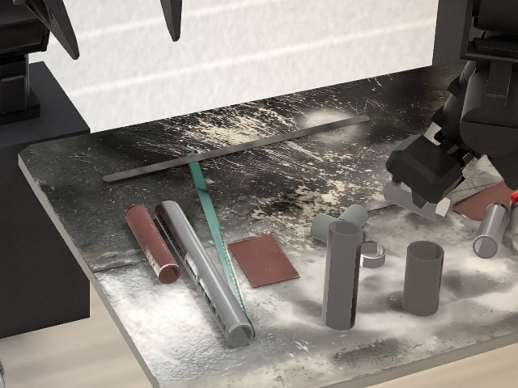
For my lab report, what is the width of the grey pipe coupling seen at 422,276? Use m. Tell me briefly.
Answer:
Width-wise, the grey pipe coupling seen at 422,276 comes in at 0.03 m.
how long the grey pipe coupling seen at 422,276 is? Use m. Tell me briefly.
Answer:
Tip to tip, the grey pipe coupling seen at 422,276 measures about 0.07 m.
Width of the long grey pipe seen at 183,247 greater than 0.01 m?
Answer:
yep
